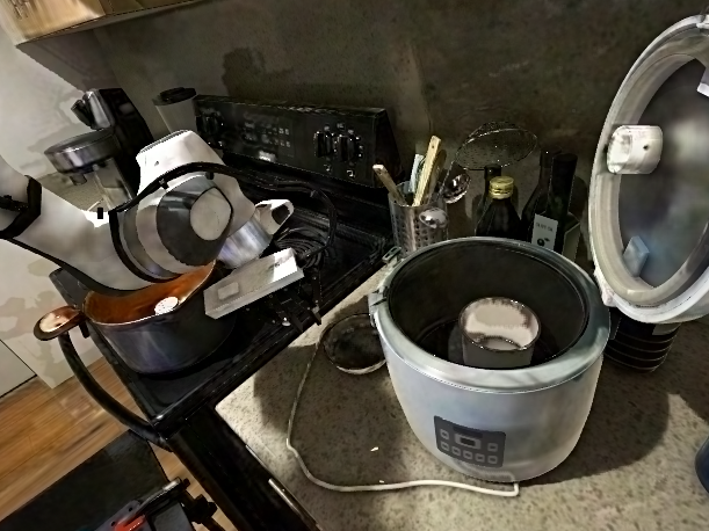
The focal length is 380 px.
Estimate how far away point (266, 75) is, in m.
1.062
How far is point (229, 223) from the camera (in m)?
0.445
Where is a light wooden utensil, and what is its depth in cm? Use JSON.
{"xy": [420, 191], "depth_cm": 78.2}
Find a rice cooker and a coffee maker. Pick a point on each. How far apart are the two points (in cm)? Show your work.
Rice cooker: at (696, 97), depth ≈ 32.7 cm
Coffee maker: at (115, 114), depth ≈ 125.1 cm
Gap in the image plane ≈ 112.1 cm
Depth gap = 125.1 - 32.7 = 92.4 cm
Distance = √(gap in the image plane² + depth gap²) = √(112.1² + 92.4²) = 145.3 cm
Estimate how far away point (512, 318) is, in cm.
57.2
